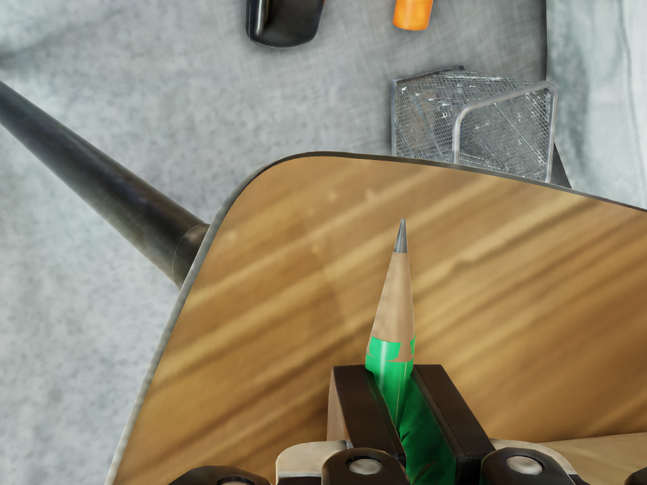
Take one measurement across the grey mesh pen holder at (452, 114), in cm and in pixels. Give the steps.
Real size ≈ 13.1 cm
Edge pixels: (391, 104), (555, 132)
Apparent size = √((555 - 391)² + (132 - 104)²) = 166 px
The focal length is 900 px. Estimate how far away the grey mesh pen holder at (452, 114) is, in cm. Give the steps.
Distance from the camera = focal length × real size / apparent size = 900 × 13.1 / 166 = 71.0 cm
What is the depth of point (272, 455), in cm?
17.5
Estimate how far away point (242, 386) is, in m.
0.168
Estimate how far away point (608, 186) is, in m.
0.753
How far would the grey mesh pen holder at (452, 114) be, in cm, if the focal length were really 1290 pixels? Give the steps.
Distance from the camera = focal length × real size / apparent size = 1290 × 13.1 / 166 = 101.8 cm
